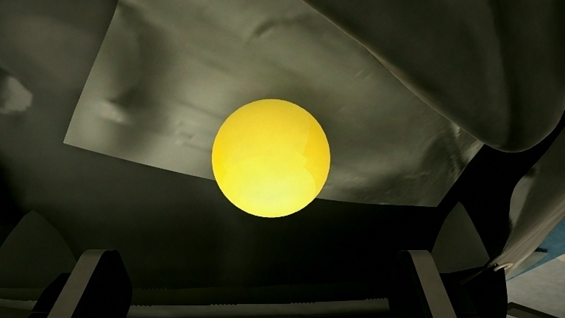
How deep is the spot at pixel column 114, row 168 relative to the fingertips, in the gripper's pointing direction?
About 9.7 cm.
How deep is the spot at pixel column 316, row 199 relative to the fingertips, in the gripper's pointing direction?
About 9.6 cm.
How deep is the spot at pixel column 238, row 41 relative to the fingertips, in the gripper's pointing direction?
About 8.3 cm.
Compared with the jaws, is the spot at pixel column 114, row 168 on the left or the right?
Left.
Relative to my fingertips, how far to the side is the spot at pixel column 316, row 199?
Right 2.7 cm.
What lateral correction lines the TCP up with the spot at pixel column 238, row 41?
Left 1.1 cm.
